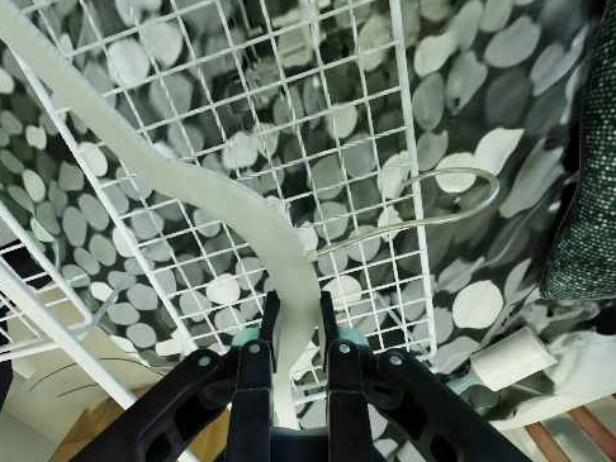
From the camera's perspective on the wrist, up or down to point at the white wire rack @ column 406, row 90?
up
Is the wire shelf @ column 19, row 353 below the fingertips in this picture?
yes
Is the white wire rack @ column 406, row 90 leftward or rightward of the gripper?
right
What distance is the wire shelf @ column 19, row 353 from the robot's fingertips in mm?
271
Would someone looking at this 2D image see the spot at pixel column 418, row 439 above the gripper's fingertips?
no
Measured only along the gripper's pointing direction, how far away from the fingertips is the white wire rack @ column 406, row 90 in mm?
115
